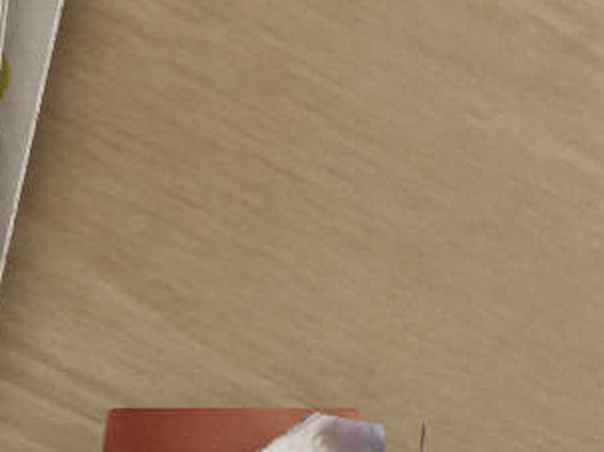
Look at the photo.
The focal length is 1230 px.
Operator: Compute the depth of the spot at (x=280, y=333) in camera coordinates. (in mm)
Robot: 181 mm
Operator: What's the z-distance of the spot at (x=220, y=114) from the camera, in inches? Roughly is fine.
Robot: 7 in
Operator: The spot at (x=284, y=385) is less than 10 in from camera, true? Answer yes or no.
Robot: yes
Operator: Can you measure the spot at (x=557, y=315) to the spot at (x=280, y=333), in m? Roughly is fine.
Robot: 0.04 m
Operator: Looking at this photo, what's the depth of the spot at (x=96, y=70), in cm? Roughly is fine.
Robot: 16 cm
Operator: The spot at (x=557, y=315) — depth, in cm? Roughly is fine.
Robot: 18 cm
